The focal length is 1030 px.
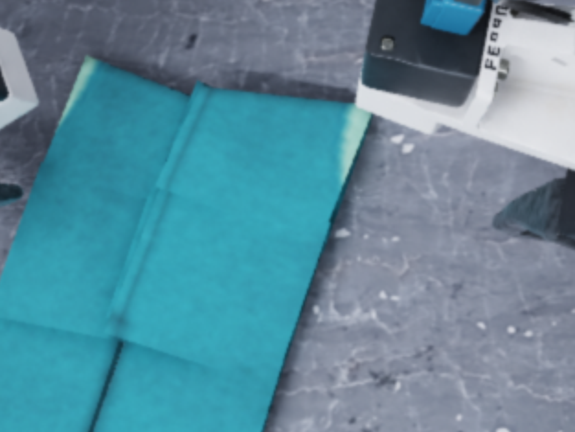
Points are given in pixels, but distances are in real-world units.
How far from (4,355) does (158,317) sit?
0.271ft

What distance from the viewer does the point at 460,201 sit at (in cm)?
47.1

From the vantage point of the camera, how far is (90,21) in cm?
57.5

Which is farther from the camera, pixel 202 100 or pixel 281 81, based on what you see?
pixel 281 81

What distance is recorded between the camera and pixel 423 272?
0.462 metres

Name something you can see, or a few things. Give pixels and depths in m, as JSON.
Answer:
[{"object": "teal folded cloth", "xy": [68, 396], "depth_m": 0.475}]

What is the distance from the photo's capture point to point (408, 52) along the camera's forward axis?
0.855ft

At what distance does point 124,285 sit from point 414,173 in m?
0.142

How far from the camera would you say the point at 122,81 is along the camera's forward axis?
0.528m

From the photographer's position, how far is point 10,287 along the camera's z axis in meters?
0.503

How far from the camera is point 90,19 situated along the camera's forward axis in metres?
0.576

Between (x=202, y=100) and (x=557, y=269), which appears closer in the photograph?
(x=557, y=269)

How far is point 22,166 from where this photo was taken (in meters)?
0.550

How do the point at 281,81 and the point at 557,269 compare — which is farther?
the point at 281,81

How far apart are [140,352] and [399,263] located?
0.122 m

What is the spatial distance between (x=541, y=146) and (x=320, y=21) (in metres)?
0.271

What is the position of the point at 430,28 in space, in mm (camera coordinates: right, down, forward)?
(36, -47, 262)

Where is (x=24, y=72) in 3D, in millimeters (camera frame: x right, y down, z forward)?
(-93, -51, 388)
